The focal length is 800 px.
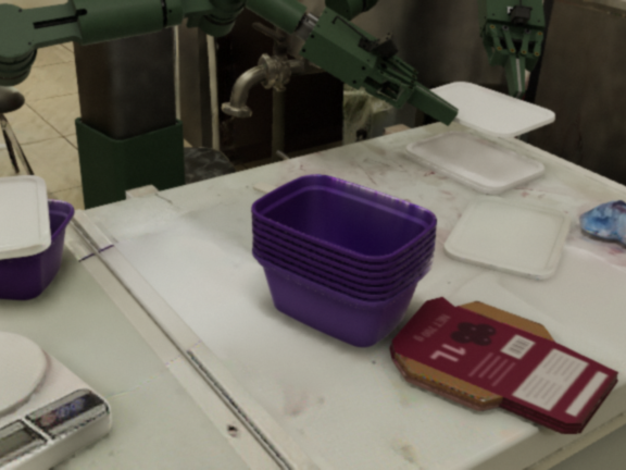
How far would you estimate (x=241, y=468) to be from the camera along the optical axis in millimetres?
648

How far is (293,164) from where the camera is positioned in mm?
1176

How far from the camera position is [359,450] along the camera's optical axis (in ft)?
2.206

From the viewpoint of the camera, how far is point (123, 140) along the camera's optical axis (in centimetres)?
132.2

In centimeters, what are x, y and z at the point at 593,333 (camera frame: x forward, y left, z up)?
(83.6, -29.0, -10.2)

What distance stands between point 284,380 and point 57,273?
0.310 metres

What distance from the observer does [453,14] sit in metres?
1.954

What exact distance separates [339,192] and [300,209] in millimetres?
46

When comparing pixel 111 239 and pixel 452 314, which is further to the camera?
pixel 111 239

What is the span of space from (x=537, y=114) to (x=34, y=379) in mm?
778

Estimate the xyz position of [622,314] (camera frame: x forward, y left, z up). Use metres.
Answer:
(0.868, -0.331, -0.086)

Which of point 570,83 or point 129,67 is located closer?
point 129,67

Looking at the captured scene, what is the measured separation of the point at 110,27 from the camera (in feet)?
3.315

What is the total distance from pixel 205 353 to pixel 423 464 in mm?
238

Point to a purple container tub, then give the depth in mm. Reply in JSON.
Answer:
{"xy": [367, 289], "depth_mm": 733}

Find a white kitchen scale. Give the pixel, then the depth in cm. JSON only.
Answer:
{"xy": [23, 420], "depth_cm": 64.6}

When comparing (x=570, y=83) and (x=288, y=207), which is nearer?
(x=288, y=207)

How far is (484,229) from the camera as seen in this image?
1013mm

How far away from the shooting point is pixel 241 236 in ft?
3.224
